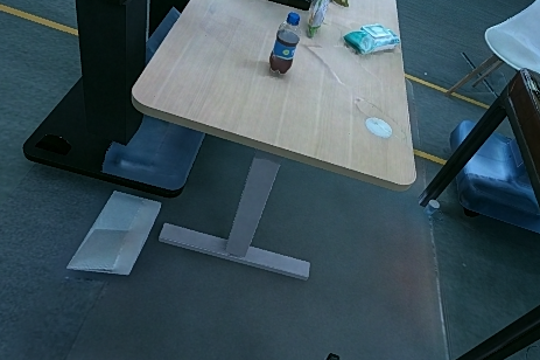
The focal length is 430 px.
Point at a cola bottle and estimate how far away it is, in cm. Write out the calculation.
Position in the image: (281, 62)
Endpoints: (277, 71), (291, 24)
Size in pixels = √((291 - 277)² + (71 - 24)²) = 49 px
Physical size ≈ 12.5 cm
Distance = focal length × physical size / size in pixels = 430 × 12.5 / 49 = 109.7 cm
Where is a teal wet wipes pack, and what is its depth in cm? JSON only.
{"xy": [366, 43], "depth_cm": 133.9}
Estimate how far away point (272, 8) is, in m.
1.38
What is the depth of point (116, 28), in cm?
119.2
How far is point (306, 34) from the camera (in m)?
1.34
